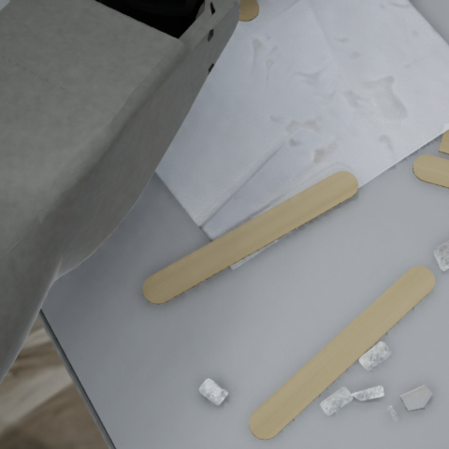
Please tell me how long the wooden stick seen at <291, 401> is. Report lengths in mm. Tell me briefly.
Around 151 millimeters, longest side.
Estimate the true distance between the wooden stick seen at <291, 401> and the grey marbled scrap seen at <442, 254>. Report lengths in mm. Tell me briefly.
Roughly 135 millimeters.
What's the minimum gripper opening that fits around the wooden stick seen at <291, 401> (mm)? Tell me briefly.
roughly 19 millimeters
